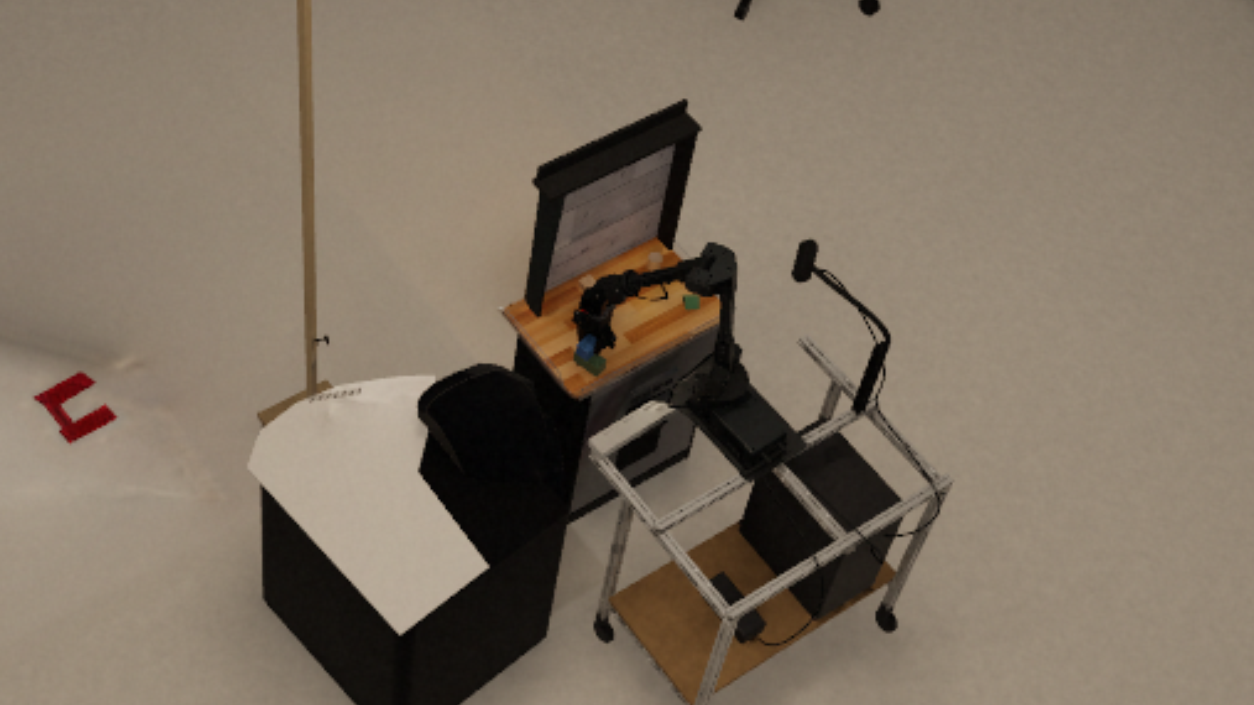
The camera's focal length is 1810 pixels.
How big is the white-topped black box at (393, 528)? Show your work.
Actual size: about 70.0 cm
Edges: (287, 408), (512, 662)
Size in the image = sqrt((512 - 287)^2 + (662 - 408)^2) = 339 px
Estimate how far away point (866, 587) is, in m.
3.668
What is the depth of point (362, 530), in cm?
330.8
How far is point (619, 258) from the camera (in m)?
3.712
